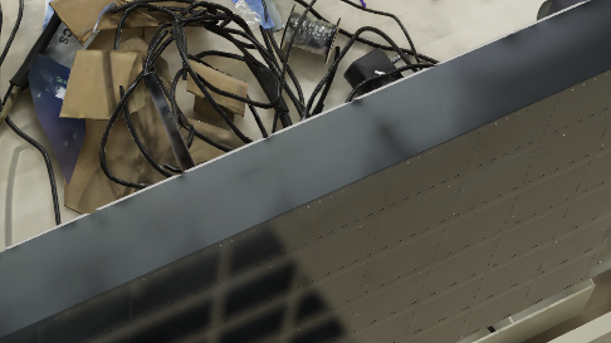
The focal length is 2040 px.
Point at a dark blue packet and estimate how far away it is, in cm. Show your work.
Location: (72, 133)
Opposite edges: (42, 55), (75, 166)
Size in pixels = sqrt((75 - 42)**2 + (166 - 55)**2) = 116 px
True size ~ 13.0 cm
Distance = focal length * true size / size in pixels = 2040 * 13.0 / 116 = 228.6 cm
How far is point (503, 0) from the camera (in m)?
2.351
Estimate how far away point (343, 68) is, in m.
2.283
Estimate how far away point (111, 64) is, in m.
2.181
